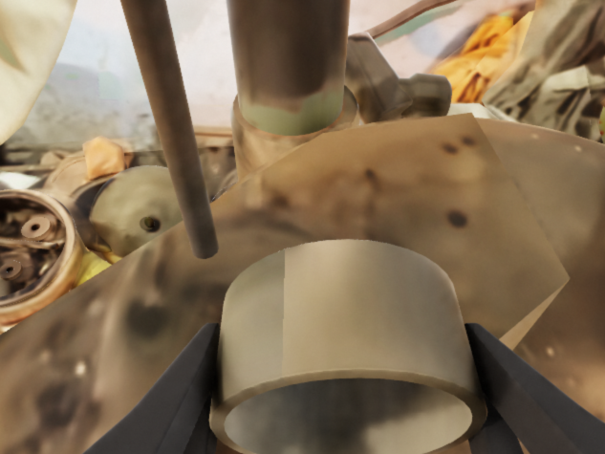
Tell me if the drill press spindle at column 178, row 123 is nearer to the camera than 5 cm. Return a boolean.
False
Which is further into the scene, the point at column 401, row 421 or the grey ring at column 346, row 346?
The point at column 401, row 421
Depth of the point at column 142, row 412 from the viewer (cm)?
7.3 cm
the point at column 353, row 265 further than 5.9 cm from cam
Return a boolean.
True
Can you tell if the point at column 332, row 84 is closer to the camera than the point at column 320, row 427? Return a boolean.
False
